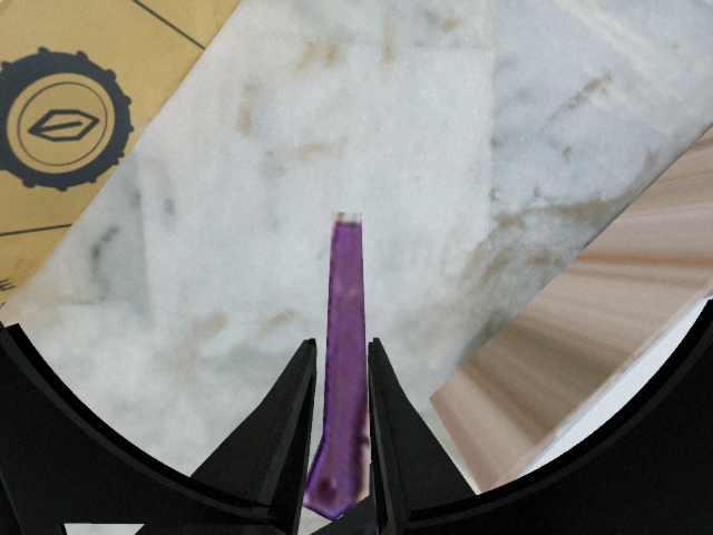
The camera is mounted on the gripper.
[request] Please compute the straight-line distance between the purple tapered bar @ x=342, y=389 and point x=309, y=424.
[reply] About 18 millimetres, straight-line.
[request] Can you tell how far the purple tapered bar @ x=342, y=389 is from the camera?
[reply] Around 101 millimetres.
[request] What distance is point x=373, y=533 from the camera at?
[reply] Roughly 148 millimetres from the viewpoint.
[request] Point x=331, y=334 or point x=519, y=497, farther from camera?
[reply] Point x=331, y=334 lies farther out.
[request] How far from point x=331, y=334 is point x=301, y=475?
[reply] Estimated: 49 millimetres.
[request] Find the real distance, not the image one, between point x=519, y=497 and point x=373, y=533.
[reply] About 210 millimetres apart.
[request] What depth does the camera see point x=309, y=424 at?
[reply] Roughly 91 millimetres.
